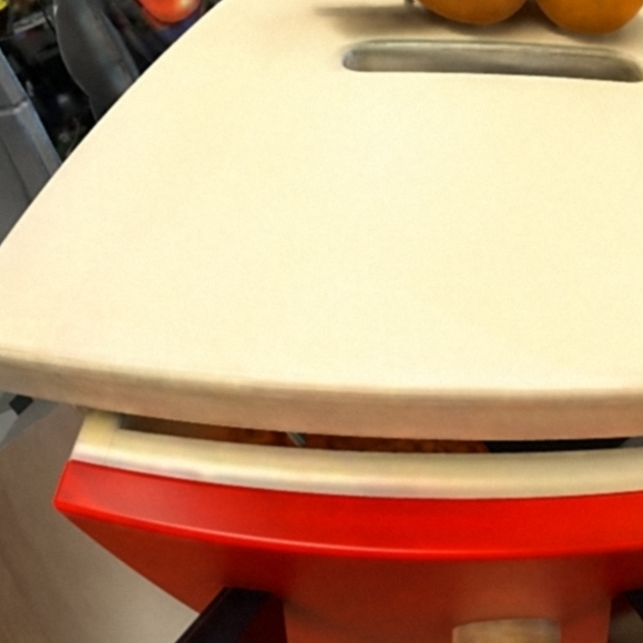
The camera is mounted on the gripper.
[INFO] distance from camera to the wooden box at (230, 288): 6.2 centimetres
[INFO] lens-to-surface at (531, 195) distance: 6.5 centimetres
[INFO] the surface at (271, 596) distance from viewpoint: 7.0 centimetres
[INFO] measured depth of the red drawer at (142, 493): 6.0 centimetres
